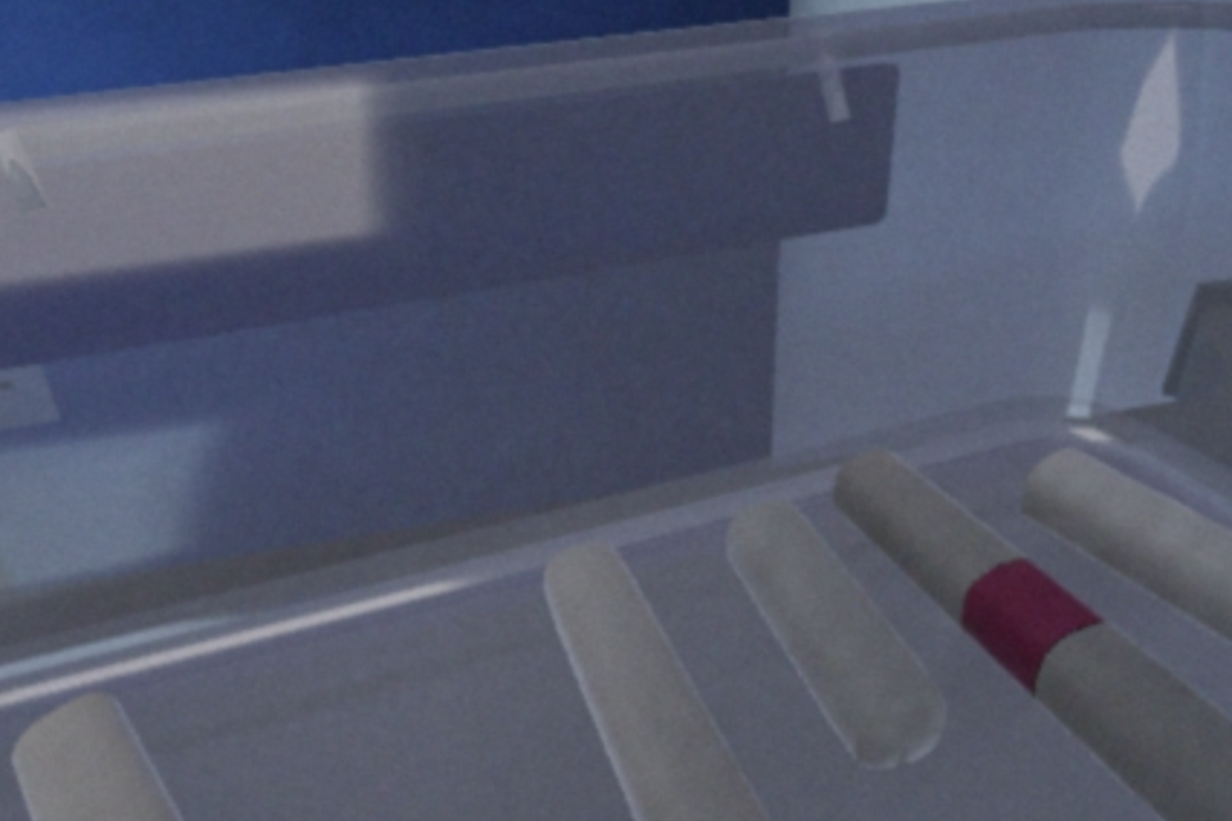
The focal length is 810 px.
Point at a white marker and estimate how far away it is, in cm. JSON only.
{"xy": [981, 573], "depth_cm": 11.1}
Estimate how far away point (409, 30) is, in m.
0.191
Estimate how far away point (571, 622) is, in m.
0.110
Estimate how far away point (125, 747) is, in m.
0.097
